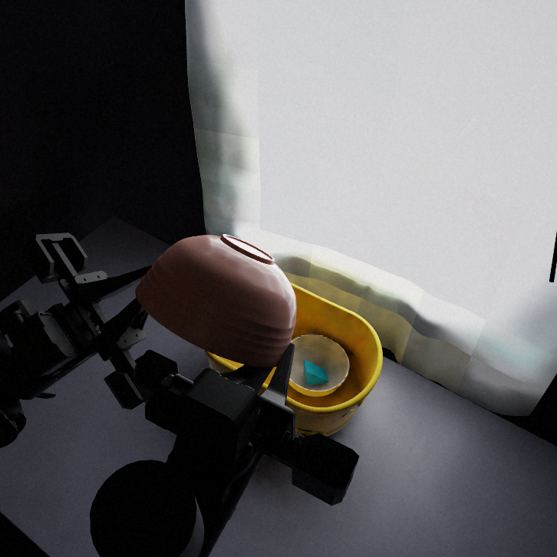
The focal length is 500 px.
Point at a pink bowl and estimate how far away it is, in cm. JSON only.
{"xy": [196, 278], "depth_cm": 39.0}
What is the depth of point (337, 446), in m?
0.350
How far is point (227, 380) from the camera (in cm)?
33.7
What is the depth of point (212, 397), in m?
0.324
